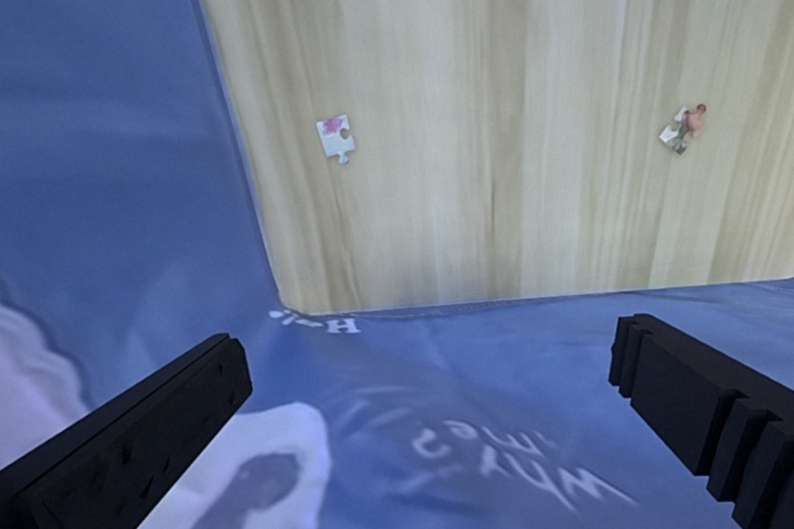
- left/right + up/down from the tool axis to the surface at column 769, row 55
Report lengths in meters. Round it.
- 0.29 metres right / 0.14 metres up
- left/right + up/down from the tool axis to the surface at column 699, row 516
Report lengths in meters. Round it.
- 0.11 metres right / 0.09 metres down
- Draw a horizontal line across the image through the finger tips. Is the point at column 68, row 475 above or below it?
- below
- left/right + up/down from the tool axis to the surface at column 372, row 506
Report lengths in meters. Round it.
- 0.02 metres left / 0.08 metres down
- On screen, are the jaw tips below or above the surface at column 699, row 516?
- above
